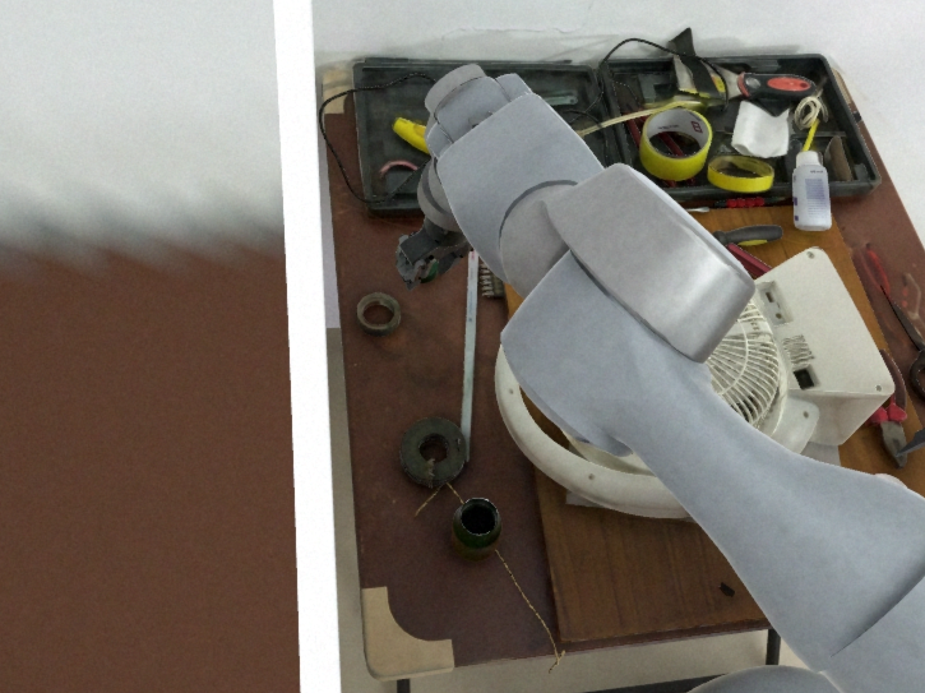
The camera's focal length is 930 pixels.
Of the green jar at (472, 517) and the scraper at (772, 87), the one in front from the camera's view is the green jar.
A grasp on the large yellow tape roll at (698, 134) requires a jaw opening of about 0.3 feet.
